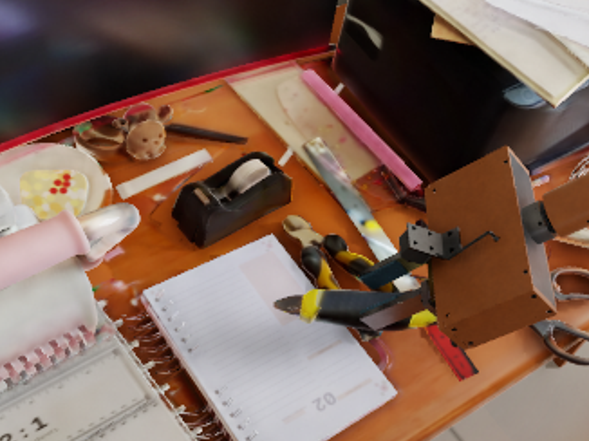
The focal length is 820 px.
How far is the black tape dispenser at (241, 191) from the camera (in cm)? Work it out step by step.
Real span ≈ 12.0 cm
Edges: (177, 226), (281, 170)
Apparent span = √((281 - 177)² + (226 - 170)²) = 118 px
Distance from the camera = focal length · real span / apparent span = 820 · 12.0 / 118 = 83.4 cm
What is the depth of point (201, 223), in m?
0.808
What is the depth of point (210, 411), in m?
0.743
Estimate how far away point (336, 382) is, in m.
0.779
